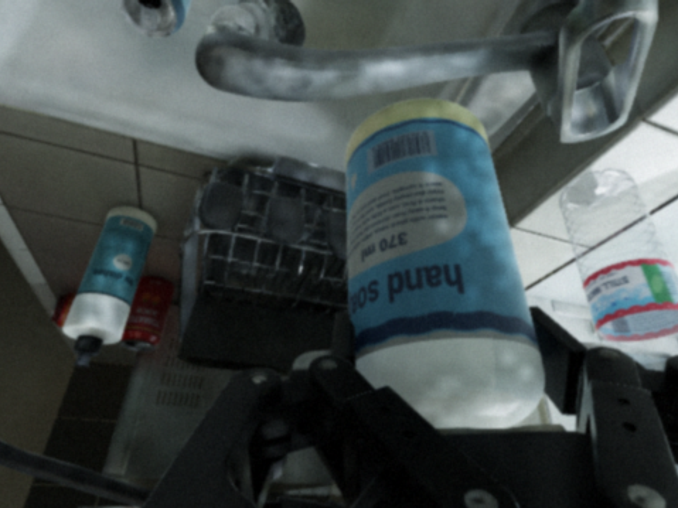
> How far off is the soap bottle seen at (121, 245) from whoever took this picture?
Around 53.5 cm.
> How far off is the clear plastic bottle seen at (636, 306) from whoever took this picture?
Around 28.8 cm.
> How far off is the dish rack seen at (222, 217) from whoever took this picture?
Around 37.5 cm.
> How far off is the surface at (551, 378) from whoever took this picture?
Around 13.2 cm.
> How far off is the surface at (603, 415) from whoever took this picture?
Around 8.3 cm.
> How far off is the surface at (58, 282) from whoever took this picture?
Around 77.1 cm.
